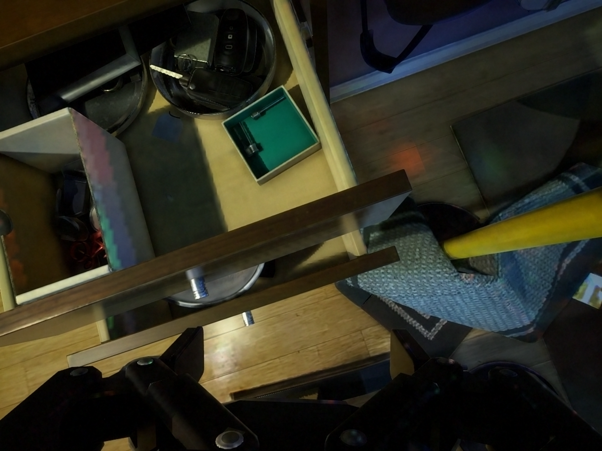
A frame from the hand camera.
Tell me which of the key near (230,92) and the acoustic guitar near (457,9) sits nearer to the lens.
the key

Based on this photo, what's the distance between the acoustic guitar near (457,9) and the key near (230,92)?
~68.5 cm

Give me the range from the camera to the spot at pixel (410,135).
~136.5 cm

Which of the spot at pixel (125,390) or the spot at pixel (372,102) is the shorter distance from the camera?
the spot at pixel (125,390)

